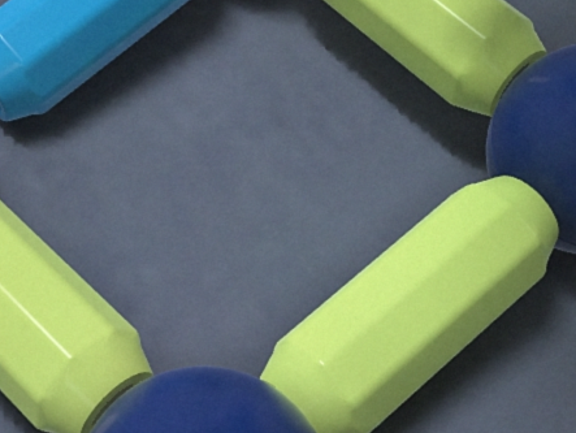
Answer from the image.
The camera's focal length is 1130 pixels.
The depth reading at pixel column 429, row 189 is 0.203m.
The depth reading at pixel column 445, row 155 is 0.208m.
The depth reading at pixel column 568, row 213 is 0.177m.
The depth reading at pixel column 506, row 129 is 0.182m.
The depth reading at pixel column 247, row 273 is 0.190m.
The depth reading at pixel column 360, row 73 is 0.219m.
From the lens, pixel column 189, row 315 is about 0.184m away.
